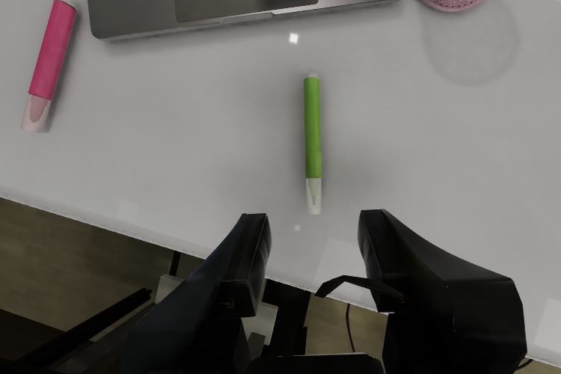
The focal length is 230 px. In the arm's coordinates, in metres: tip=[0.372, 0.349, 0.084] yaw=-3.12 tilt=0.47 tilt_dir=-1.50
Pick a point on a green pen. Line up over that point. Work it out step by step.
Green pen: pixel (316, 168)
Spot straight below the gripper: (316, 210)
Error right in the image ≈ 0.001 m
Error up in the image ≈ 0.037 m
Image right, in the arm's axes = (cos(yaw), sin(yaw)) = (cos(-3.12), sin(-3.12)) = (-1.000, -0.022)
Image up, in the arm's axes = (-sin(yaw), cos(yaw)) = (0.022, -1.000)
Move = error right × image right + error up × image up = 0.001 × (-1.000, -0.022) + 0.037 × (0.022, -1.000) = (0.000, -0.037) m
Goal = tip + move = (0.372, 0.349) + (0.000, -0.037) = (0.372, 0.312) m
Length of the move = √(0.000² + (-0.037)²) = 0.037 m
Lined up to begin with (within 0.02 m)? 0.037 ≥ 0.02, so no
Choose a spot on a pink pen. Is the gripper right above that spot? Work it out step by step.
Pink pen: pixel (45, 90)
Spot straight below the gripper: (316, 210)
Error right in the image ≈ -0.249 m
Error up in the image ≈ 0.118 m
Image right, in the arm's axes = (cos(yaw), sin(yaw)) = (cos(-3.12), sin(-3.12)) = (-1.000, -0.022)
Image up, in the arm's axes = (-sin(yaw), cos(yaw)) = (0.022, -1.000)
Move = error right × image right + error up × image up = -0.249 × (-1.000, -0.022) + 0.118 × (0.022, -1.000) = (0.252, -0.113) m
Goal = tip + move = (0.372, 0.349) + (0.252, -0.113) = (0.624, 0.236) m
Length of the move = √(0.252² + (-0.113)²) = 0.276 m
Lined up (within 0.02 m)? 0.276 ≥ 0.02, so no
